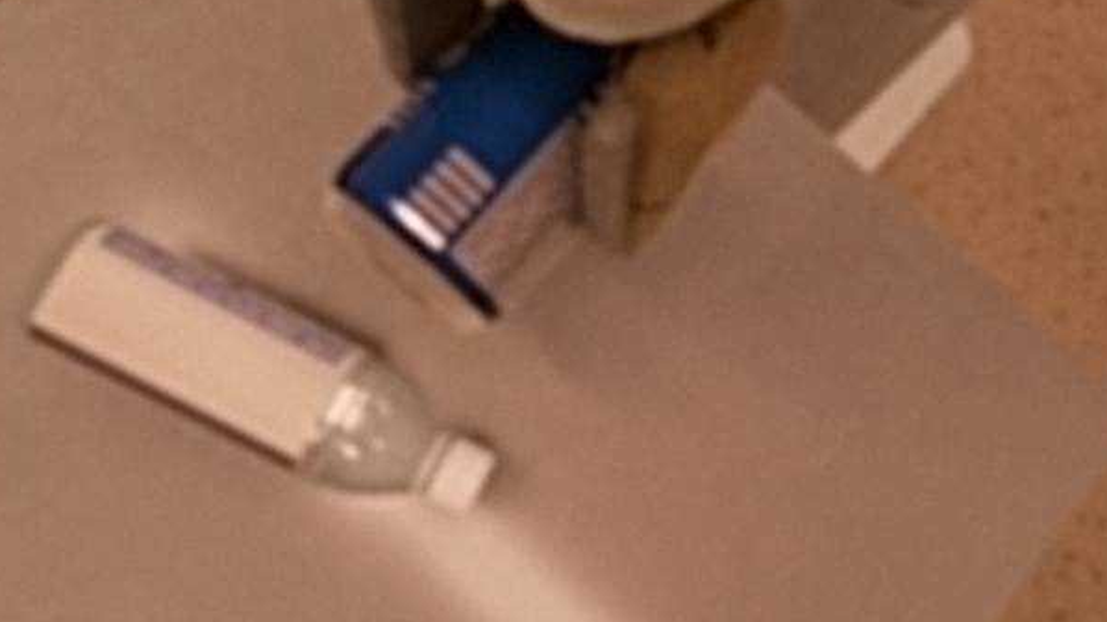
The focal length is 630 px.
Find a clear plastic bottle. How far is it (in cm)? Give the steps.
Position in the image: (165, 330)
Opposite edges: (40, 264), (440, 470)
Apparent span = √((440 − 40)² + (470 − 264)²) = 450 px
Actual span ≈ 17.6 cm
Distance from the camera = focal length × actual span / apparent span = 630 × 17.6 / 450 = 24.6 cm
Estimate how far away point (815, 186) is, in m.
0.340
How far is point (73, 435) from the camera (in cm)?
29.9
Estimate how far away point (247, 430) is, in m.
0.249
